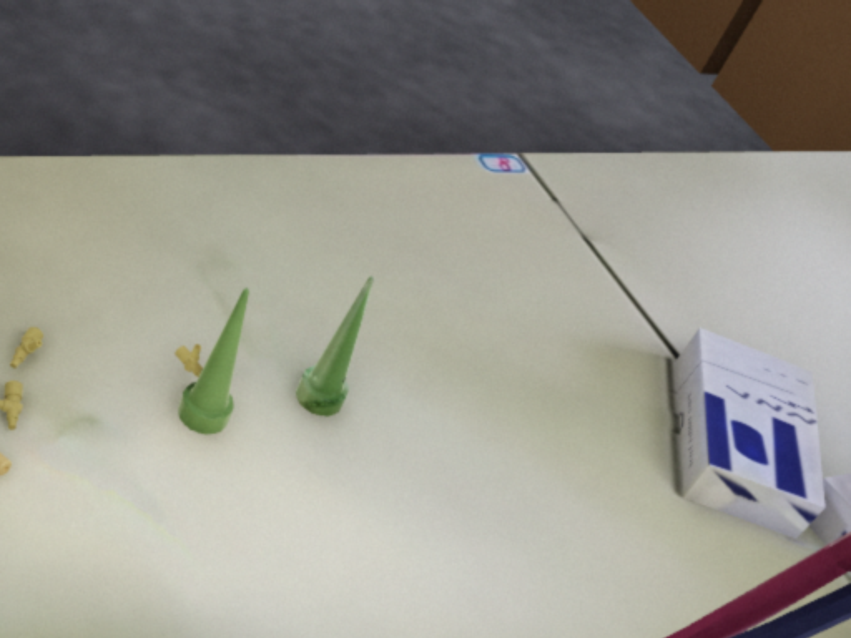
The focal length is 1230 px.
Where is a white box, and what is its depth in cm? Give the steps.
Pixel: (747, 387)
Endpoints: (679, 436), (817, 429)
Span in pixels = sqrt((817 - 679)^2 + (436 - 429)^2) = 138 px
Actual span: about 9.3 cm
Depth = focal length * actual span / span in pixels = 1230 * 9.3 / 138 = 82.9 cm
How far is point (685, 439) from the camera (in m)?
0.825
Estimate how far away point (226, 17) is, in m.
2.539
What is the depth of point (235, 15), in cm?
255.4
